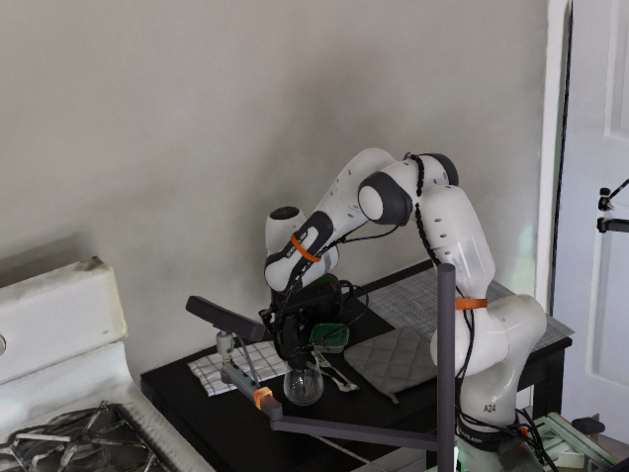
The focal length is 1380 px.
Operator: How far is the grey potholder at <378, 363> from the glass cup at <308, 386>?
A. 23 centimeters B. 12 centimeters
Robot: A.
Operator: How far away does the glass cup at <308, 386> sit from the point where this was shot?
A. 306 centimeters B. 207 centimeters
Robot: A.
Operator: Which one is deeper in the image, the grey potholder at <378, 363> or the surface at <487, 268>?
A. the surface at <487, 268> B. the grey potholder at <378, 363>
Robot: B.
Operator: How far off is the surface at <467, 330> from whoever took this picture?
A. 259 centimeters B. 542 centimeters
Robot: A.
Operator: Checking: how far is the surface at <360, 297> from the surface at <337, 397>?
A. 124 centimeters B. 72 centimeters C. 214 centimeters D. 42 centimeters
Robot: D.
